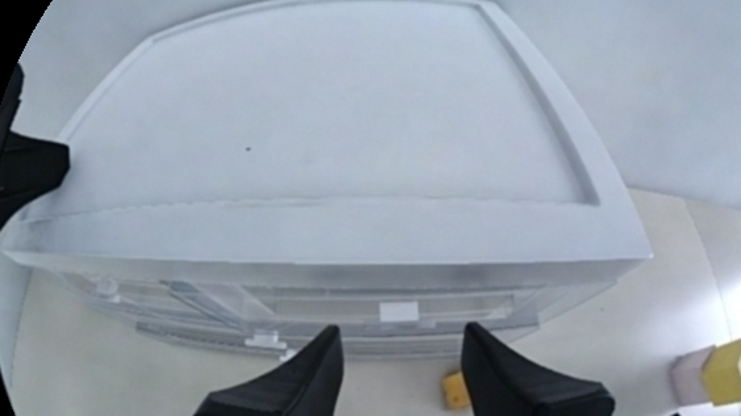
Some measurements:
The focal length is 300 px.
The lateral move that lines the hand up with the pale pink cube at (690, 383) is 0.380 m to the right.
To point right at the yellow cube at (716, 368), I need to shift 0.378 m to the right and 0.125 m down.
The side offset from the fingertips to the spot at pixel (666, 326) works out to 0.388 m to the right.
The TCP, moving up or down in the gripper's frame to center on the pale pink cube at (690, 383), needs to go 0.169 m down.
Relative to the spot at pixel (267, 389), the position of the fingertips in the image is higher.
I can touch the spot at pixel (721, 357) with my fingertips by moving 0.396 m to the right, 0.118 m down and 0.030 m forward.
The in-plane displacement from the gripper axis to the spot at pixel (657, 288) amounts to 0.389 m to the right and 0.082 m down.
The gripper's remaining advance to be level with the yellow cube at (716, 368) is 0.024 m.
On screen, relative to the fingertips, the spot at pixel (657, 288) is higher.
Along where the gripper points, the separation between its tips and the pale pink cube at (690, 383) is 0.052 m.
